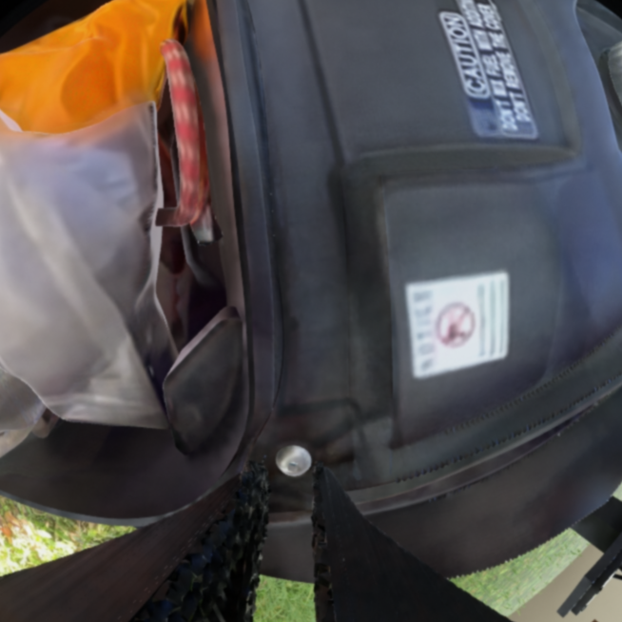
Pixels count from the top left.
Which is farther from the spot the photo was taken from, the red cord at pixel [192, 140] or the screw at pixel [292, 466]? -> the red cord
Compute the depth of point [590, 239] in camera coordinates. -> approx. 3.1 in
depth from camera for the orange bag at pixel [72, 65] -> approx. 3.2 in
